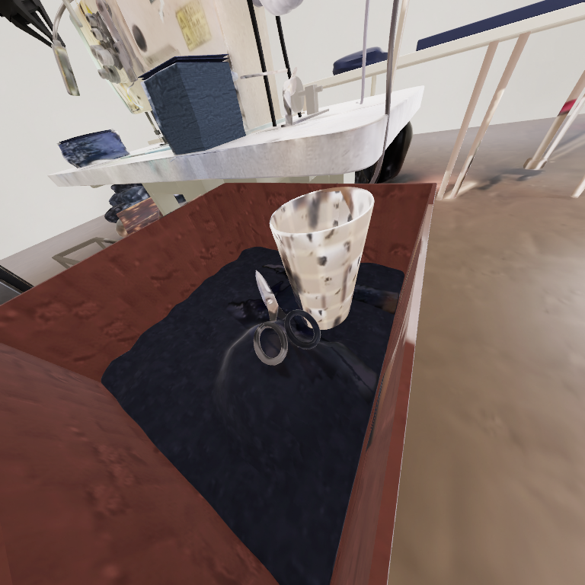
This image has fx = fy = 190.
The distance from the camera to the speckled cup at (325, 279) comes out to 18 centimetres.
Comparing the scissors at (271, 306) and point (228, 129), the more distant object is point (228, 129).
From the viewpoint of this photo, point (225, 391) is 19 centimetres away.
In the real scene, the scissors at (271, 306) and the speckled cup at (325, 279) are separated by 7 centimetres, point to point.
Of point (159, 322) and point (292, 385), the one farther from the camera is point (159, 322).
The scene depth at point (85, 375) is 26 centimetres.
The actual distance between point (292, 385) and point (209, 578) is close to 11 centimetres.
